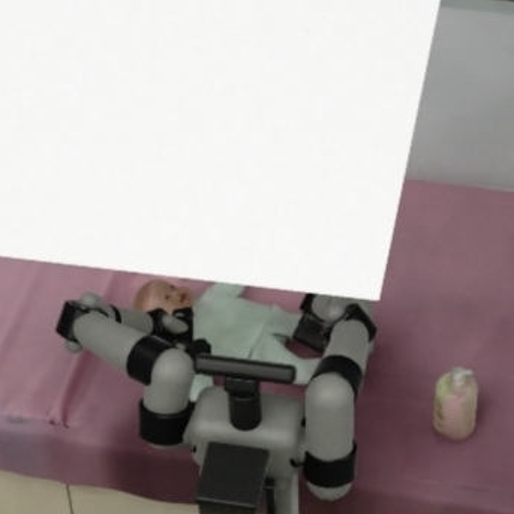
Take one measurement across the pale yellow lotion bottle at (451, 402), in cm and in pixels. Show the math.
True size: about 8.1 cm
Endpoints: (434, 401), (476, 405)
Apparent size = sqrt((476 - 434)^2 + (405 - 401)^2) = 42 px
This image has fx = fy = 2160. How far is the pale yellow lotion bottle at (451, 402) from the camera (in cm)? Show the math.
Distance = focal length * true size / apparent size = 2160 * 8.1 / 42 = 416.6 cm
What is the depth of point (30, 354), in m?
4.593
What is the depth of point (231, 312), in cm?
451.7
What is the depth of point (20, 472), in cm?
458.9
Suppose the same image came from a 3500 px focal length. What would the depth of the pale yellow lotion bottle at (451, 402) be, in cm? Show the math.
Distance = focal length * true size / apparent size = 3500 * 8.1 / 42 = 675.0 cm
